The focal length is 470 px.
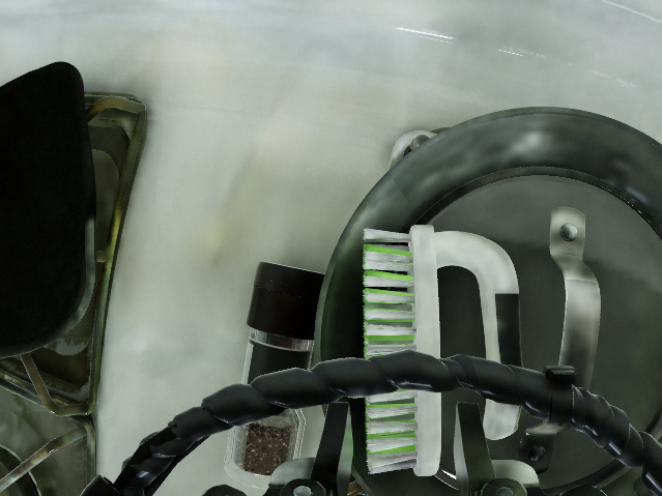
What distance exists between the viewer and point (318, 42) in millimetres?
277

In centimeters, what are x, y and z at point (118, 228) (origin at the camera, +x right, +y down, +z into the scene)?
(-14.2, -1.5, 29.5)

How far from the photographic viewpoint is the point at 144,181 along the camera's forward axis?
0.974ft

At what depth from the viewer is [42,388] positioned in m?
0.262

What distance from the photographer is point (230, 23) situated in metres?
0.284

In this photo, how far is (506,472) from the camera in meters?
0.110

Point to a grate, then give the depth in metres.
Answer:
(50, 402), 0.261 metres

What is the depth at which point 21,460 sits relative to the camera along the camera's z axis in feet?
1.039

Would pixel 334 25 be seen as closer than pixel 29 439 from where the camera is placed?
Yes

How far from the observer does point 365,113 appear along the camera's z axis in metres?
0.276

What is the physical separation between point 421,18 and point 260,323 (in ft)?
0.625

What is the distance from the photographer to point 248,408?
0.399 feet

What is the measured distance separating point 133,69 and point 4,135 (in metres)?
0.101

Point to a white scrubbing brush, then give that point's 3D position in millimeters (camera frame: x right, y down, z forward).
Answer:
(463, 248), at (52, 0, 183)

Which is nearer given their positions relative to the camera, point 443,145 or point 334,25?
point 443,145

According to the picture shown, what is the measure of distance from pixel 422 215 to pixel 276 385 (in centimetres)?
11.7

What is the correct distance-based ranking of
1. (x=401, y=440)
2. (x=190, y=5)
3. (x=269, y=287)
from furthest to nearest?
(x=190, y=5) → (x=269, y=287) → (x=401, y=440)

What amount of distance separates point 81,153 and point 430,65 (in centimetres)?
21.5

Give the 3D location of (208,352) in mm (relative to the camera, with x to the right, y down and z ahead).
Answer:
(-76, 62, 280)
